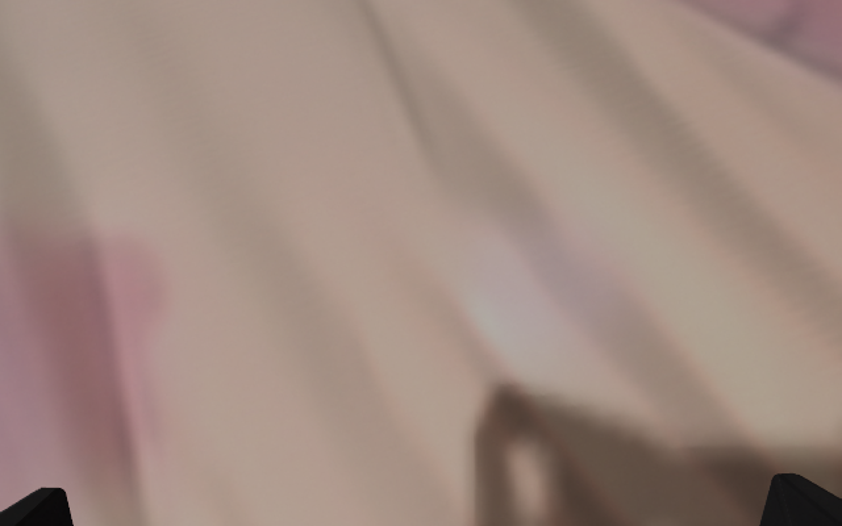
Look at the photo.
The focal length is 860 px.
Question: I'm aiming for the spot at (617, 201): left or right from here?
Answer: right

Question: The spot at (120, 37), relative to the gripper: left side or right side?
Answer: left

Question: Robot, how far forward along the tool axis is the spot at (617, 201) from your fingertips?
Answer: 14.7 centimeters

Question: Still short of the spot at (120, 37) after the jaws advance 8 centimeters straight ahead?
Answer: yes

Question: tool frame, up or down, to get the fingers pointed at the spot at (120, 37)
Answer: up

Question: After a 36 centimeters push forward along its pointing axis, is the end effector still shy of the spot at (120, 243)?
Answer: no

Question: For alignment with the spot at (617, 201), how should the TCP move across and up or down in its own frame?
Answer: right by 5.9 centimeters, down by 2.0 centimeters

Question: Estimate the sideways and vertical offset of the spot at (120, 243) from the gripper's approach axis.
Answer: left by 8.8 centimeters, down by 3.2 centimeters

